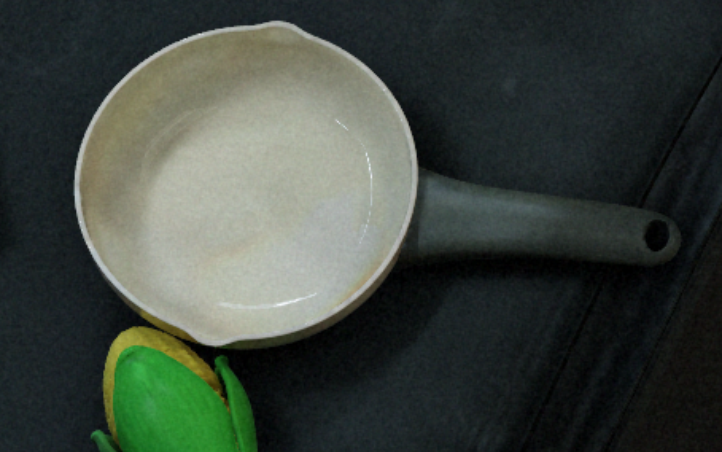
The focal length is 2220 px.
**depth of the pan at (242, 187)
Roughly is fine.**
79 cm

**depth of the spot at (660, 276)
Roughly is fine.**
75 cm

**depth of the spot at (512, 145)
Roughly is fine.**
78 cm

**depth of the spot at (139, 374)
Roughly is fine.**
73 cm

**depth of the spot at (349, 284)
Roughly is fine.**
77 cm

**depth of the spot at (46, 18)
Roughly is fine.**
85 cm

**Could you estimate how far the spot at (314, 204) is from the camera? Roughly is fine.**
78 cm

